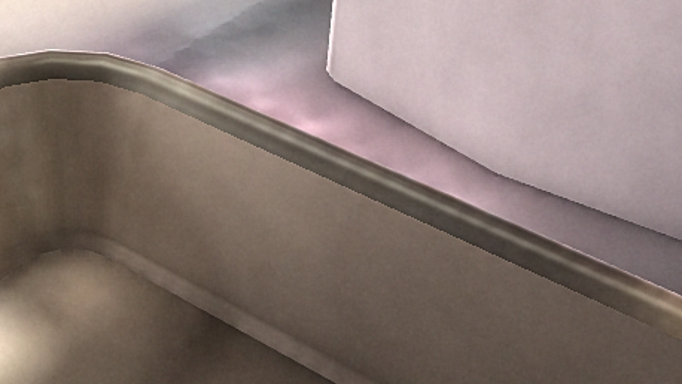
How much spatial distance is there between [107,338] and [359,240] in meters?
0.056

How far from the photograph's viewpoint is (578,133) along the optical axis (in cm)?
49.4

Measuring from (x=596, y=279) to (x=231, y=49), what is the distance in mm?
448

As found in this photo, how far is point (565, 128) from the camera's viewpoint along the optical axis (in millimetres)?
495

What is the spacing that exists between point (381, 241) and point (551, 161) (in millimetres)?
343

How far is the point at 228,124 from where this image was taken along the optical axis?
188mm

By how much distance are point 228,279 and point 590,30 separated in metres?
0.306

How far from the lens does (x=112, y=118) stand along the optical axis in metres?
0.199

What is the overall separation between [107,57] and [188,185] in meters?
0.032

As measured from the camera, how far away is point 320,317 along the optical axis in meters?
0.194

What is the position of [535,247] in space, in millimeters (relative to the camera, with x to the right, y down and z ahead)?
(33, 9, 171)

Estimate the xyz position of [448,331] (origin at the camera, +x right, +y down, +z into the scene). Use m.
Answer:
(0.019, 0.026, 0.182)

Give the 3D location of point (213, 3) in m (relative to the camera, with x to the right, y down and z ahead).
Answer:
(-0.084, -0.125, 0.631)

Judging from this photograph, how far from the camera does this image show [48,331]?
0.193 m

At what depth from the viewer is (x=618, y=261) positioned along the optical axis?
1.607 feet

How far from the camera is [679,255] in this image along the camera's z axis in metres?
0.500

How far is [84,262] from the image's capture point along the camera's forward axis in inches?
8.23
